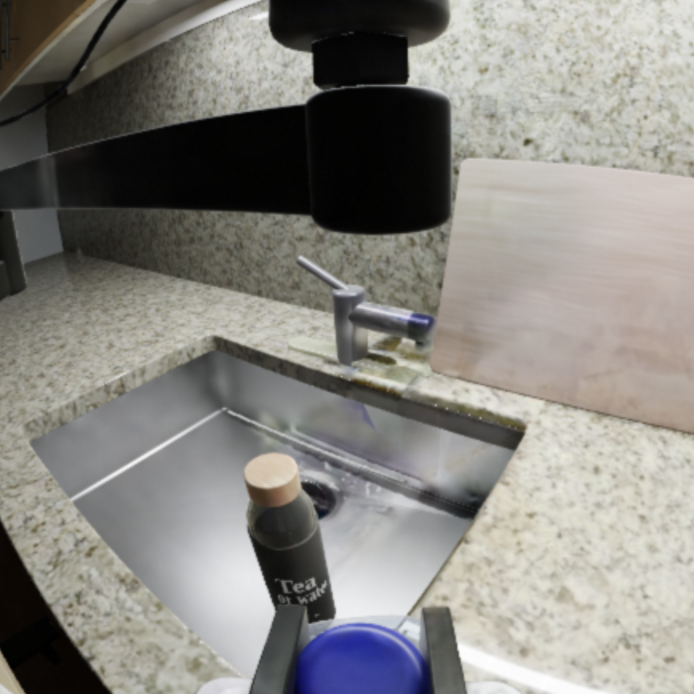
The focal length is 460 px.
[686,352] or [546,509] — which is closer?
[546,509]

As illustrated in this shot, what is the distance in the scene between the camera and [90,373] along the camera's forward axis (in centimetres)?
68.8

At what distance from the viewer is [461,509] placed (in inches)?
24.23

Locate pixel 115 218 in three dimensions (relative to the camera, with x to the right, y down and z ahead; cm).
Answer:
(-72.1, -38.2, 127.9)

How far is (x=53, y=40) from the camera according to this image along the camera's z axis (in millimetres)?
655

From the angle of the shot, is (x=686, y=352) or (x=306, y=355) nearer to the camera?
(x=686, y=352)

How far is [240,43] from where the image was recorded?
0.74 metres

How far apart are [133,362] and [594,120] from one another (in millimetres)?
767

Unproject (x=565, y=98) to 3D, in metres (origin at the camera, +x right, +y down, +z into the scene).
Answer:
(0.269, -0.306, 0.472)

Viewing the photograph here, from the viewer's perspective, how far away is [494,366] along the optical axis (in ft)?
1.89

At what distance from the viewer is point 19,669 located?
0.93 m

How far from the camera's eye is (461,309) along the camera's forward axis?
60.0 cm

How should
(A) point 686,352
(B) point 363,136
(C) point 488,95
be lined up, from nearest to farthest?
(B) point 363,136
(A) point 686,352
(C) point 488,95

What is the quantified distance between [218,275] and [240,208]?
98.1 centimetres

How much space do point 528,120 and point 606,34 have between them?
6.21 inches

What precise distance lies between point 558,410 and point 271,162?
0.52 m

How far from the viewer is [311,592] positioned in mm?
418
